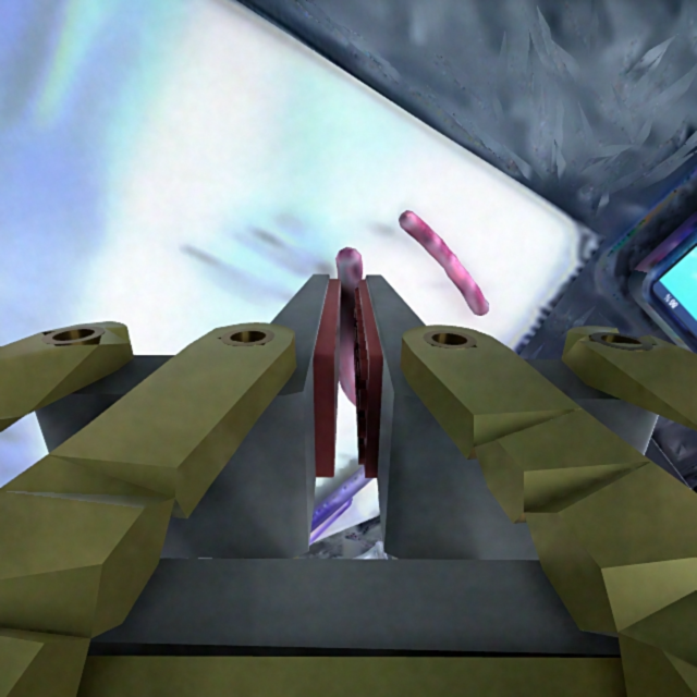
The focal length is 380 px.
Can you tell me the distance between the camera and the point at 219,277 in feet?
0.44

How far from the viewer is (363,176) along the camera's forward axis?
127mm

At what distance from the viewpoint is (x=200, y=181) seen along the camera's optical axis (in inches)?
4.95

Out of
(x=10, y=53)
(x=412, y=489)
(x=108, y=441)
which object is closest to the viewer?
(x=108, y=441)

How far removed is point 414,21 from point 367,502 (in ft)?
0.59

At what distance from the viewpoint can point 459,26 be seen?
0.12 meters

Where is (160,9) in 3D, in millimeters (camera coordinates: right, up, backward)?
(-55, 99, -111)

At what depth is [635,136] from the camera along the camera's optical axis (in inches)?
5.15

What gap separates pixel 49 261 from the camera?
0.13 meters

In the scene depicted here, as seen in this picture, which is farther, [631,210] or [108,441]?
[631,210]

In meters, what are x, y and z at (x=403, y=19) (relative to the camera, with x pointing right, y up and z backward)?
(0.017, 0.103, -0.119)

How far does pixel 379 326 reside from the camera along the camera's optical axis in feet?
0.21

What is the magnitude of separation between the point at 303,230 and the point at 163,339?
2.57 inches

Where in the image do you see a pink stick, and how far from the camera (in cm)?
(459, 279), 13.5 cm

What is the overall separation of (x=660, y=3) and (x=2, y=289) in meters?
0.24

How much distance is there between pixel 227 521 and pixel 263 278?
10.2 centimetres

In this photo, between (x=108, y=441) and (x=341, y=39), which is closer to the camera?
(x=108, y=441)

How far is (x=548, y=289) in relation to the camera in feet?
0.47
